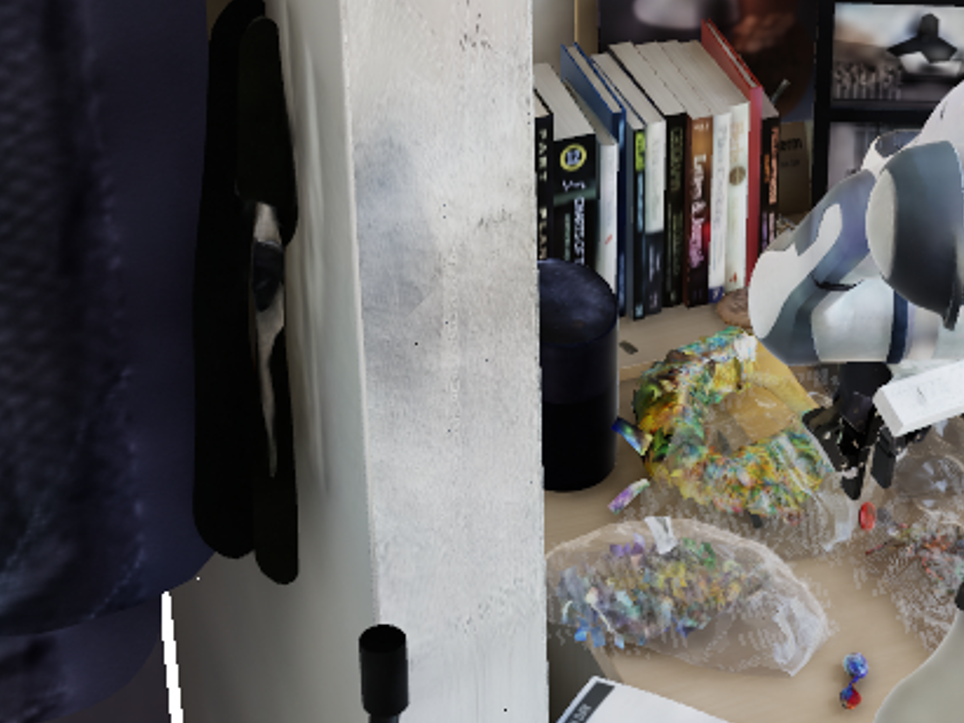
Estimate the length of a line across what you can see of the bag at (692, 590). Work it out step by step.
Physical size ≈ 11.2 cm
Endpoints: (683, 659), (701, 523)
Size in pixels = √((701 - 683)² + (659 - 523)²) = 137 px
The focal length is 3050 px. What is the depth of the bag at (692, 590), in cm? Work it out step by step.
Depth = focal length × physical size / size in pixels = 3050 × 11.2 / 137 = 249.3 cm
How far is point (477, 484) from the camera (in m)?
2.158
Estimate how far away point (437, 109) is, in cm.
198.9
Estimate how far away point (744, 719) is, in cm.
241.1
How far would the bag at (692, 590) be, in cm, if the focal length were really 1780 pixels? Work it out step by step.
Depth = focal length × physical size / size in pixels = 1780 × 11.2 / 137 = 145.5 cm
